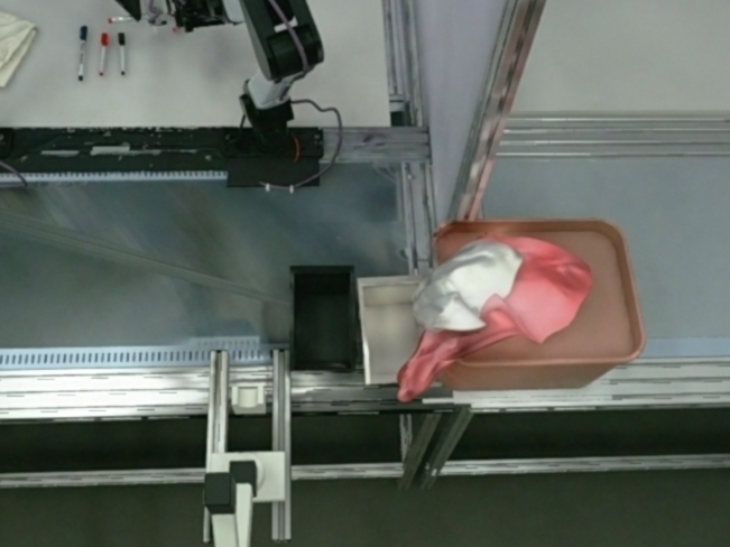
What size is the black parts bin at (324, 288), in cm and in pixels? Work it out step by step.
Real size ≈ 18.5 cm
Edges: (322, 265), (322, 370)
Size in pixels = 370 - 265 = 105 px
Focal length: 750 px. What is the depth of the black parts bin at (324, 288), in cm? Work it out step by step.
Depth = focal length * real size / size in pixels = 750 * 18.5 / 105 = 132.1 cm
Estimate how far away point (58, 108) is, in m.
1.51
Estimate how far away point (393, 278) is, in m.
1.30
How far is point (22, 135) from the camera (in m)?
1.48
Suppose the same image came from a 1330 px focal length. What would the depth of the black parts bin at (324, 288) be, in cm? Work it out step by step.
Depth = focal length * real size / size in pixels = 1330 * 18.5 / 105 = 234.3 cm
